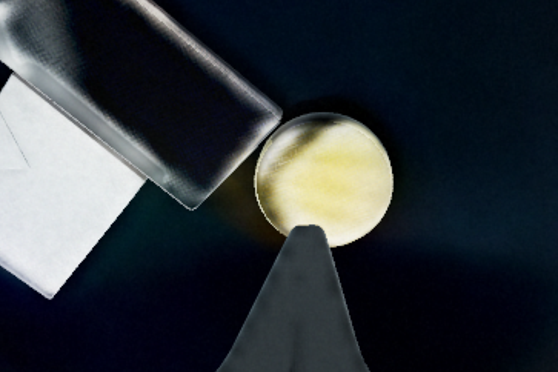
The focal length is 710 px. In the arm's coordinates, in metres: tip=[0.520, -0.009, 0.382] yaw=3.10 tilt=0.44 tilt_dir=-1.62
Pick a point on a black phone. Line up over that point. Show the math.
Black phone: at (77, 16)
Where the gripper would land: (332, 14)
Offset right in the picture ≈ -0.136 m
Offset up in the picture ≈ 0.001 m
Picture right, in the arm's axes = (cos(yaw), sin(yaw)) = (cos(3.10), sin(3.10)) = (-0.999, 0.042)
Picture up, in the arm's axes = (-sin(yaw), cos(yaw)) = (-0.042, -0.999)
Move = offset right × picture right + offset up × picture up = -0.136 × (-0.999, 0.042) + 0.001 × (-0.042, -0.999) = (0.136, -0.007) m
Goal = tip + move = (0.520, -0.009) + (0.136, -0.007) = (0.656, -0.016) m
Distance to move = √(0.136² + (-0.007)²) = 0.136 m
Lined up before moving (within 0.02 m)? 0.136 ≥ 0.02, so no
